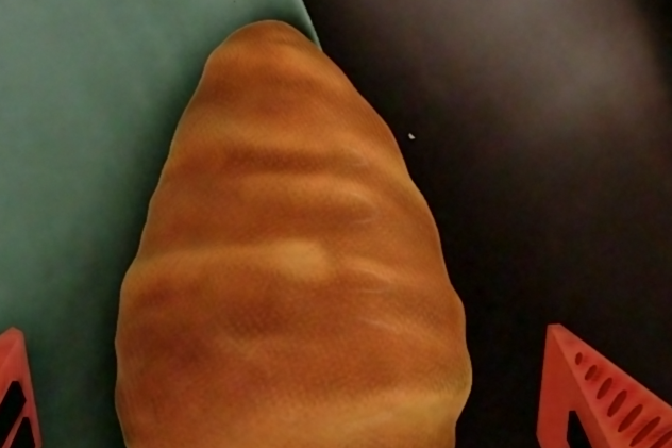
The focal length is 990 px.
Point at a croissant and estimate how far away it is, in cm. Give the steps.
Location: (274, 260)
Opposite edges: (119, 310), (464, 310)
Apparent span = 464 - 119 = 345 px
Physical span ~ 6.7 cm
Distance = focal length * physical span / apparent span = 990 * 6.7 / 345 = 19.2 cm
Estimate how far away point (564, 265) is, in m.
0.283
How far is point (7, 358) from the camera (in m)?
0.175
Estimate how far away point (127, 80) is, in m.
0.224
